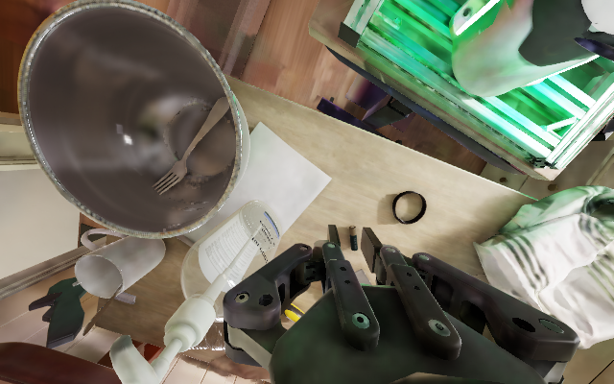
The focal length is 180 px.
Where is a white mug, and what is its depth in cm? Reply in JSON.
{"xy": [128, 269], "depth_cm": 29.4}
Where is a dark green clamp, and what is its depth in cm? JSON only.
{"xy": [60, 298], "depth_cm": 36.1}
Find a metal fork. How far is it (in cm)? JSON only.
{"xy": [181, 166], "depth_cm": 31.2}
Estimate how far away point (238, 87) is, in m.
0.31
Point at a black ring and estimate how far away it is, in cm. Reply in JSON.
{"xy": [423, 201], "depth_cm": 33.6}
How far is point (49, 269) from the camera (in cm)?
55.3
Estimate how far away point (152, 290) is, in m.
0.41
